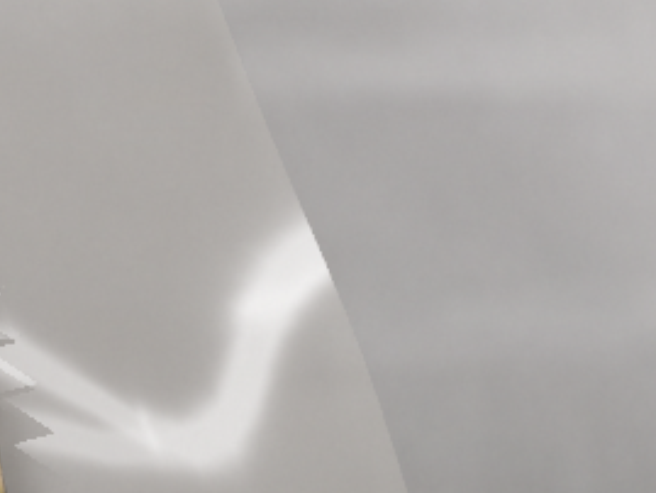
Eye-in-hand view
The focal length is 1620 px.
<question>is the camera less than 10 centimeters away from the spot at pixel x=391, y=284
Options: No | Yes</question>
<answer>No</answer>
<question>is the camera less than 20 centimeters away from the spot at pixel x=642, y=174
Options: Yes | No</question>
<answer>No</answer>
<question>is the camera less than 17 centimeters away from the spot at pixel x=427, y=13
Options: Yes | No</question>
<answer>No</answer>
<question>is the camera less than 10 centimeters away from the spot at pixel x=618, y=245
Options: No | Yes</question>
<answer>No</answer>
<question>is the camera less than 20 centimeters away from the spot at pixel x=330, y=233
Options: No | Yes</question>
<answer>No</answer>
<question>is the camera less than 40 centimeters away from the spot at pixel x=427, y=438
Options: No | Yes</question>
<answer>Yes</answer>
